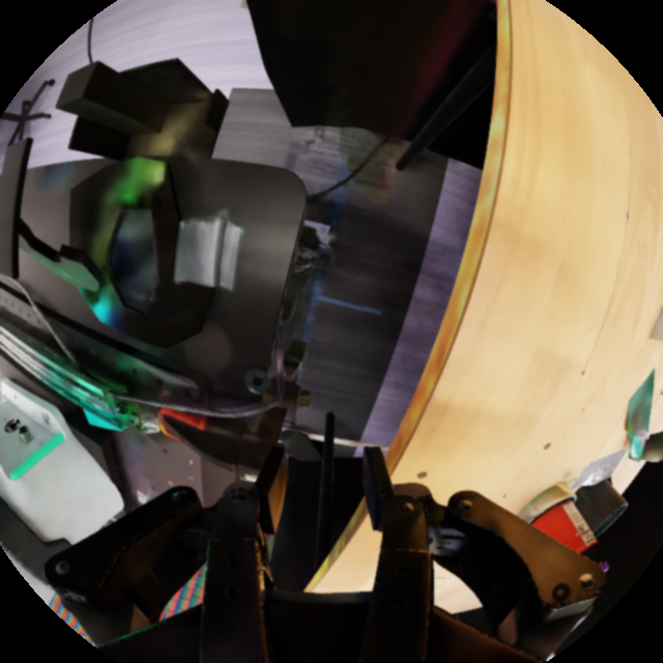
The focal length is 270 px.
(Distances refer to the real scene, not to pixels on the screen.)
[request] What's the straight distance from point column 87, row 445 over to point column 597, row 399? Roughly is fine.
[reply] About 19 inches.
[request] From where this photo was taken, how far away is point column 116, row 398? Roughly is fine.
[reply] About 6 inches.
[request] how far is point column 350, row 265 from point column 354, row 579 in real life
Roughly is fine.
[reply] About 36 inches.
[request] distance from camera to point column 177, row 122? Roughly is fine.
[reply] About 5 inches.
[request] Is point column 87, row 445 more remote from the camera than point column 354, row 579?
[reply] No.
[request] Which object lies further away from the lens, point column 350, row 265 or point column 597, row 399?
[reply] Point column 350, row 265.
